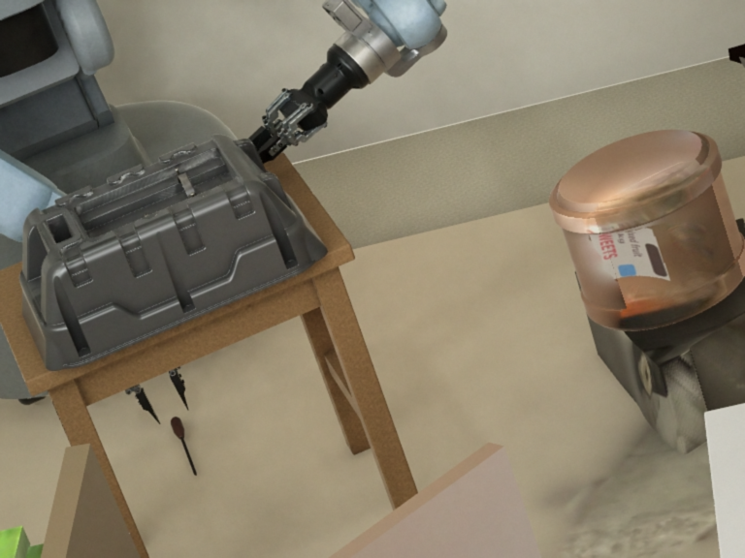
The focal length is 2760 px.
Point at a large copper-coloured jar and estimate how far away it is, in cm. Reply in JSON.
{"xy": [675, 228], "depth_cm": 357.1}
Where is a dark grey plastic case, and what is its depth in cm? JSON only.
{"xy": [169, 267], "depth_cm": 339.4}
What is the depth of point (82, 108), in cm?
425.7
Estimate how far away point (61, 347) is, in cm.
338.9
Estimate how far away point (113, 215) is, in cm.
347.7
